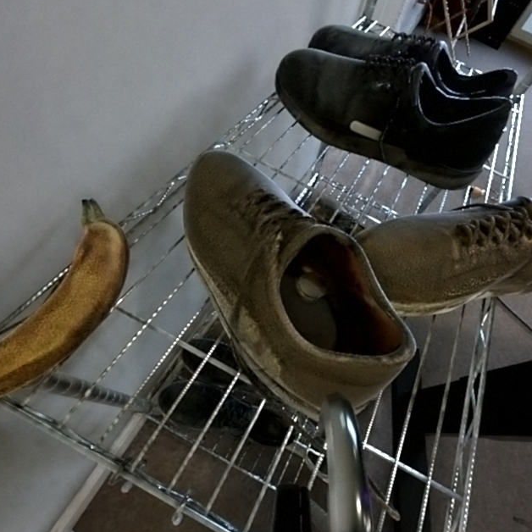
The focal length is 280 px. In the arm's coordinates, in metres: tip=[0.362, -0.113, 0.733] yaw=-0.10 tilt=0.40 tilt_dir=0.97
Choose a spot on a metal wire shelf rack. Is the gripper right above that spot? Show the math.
Metal wire shelf rack: pixel (69, 385)
Going straight down, the gripper lands at: (246, 441)
Gap right in the picture ≈ -0.209 m
Gap up in the picture ≈ 0.064 m
Picture right, in the arm's axes = (cos(yaw), sin(yaw)) = (cos(-0.10), sin(-0.10)) = (0.995, -0.100)
Picture up, in the arm's axes = (-sin(yaw), cos(yaw)) = (0.100, 0.995)
Move = gap right × picture right + gap up × picture up = -0.209 × (0.995, -0.100) + 0.064 × (0.100, 0.995) = (-0.202, 0.085) m
New position = tip + move = (0.362, -0.113) + (-0.202, 0.085) = (0.160, -0.028) m
Length of the move = √((-0.202)² + 0.085²) = 0.219 m
Lined up (within 0.02 m)? 0.219 ≥ 0.02, so no
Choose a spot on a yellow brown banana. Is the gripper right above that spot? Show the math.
Yellow brown banana: pixel (91, 290)
Going straight down, the gripper lands at: (246, 441)
Gap right in the picture ≈ -0.127 m
Gap up in the picture ≈ 0.104 m
Picture right, in the arm's axes = (cos(yaw), sin(yaw)) = (cos(-0.10), sin(-0.10)) = (0.995, -0.100)
Picture up, in the arm's axes = (-sin(yaw), cos(yaw)) = (0.100, 0.995)
Move = gap right × picture right + gap up × picture up = -0.127 × (0.995, -0.100) + 0.104 × (0.100, 0.995) = (-0.116, 0.116) m
New position = tip + move = (0.362, -0.113) + (-0.116, 0.116) = (0.246, 0.003) m
Length of the move = √((-0.116)² + 0.116²) = 0.164 m
Lined up (within 0.02 m)? 0.164 ≥ 0.02, so no
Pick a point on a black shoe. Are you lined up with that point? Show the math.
Black shoe: pixel (323, 94)
Going straight down, the gripper lands at: (246, 441)
Gap right in the picture ≈ 0.045 m
Gap up in the picture ≈ 0.401 m
Picture right, in the arm's axes = (cos(yaw), sin(yaw)) = (cos(-0.10), sin(-0.10)) = (0.995, -0.100)
Picture up, in the arm's axes = (-sin(yaw), cos(yaw)) = (0.100, 0.995)
Move = gap right × picture right + gap up × picture up = 0.045 × (0.995, -0.100) + 0.401 × (0.100, 0.995) = (0.085, 0.394) m
New position = tip + move = (0.362, -0.113) + (0.085, 0.394) = (0.447, 0.281) m
Length of the move = √(0.085² + 0.394²) = 0.403 m
Lined up (within 0.02 m)? 0.403 ≥ 0.02, so no
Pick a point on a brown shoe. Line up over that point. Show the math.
Brown shoe: pixel (263, 255)
Going straight down, the gripper lands at: (246, 441)
Gap right in the picture ≈ -0.015 m, ignoring height (the point only appears right of the landing spot because of the viewpoint)
Gap up in the picture ≈ 0.129 m
Picture right, in the arm's axes = (cos(yaw), sin(yaw)) = (cos(-0.10), sin(-0.10)) = (0.995, -0.100)
Picture up, in the arm's axes = (-sin(yaw), cos(yaw)) = (0.100, 0.995)
Move = gap right × picture right + gap up × picture up = -0.015 × (0.995, -0.100) + 0.129 × (0.100, 0.995) = (-0.002, 0.130) m
New position = tip + move = (0.362, -0.113) + (-0.002, 0.130) = (0.360, 0.017) m
Length of the move = √((-0.002)² + 0.130²) = 0.130 m
Lined up already (within 0.02 m)? 0.130 ≥ 0.02, so no
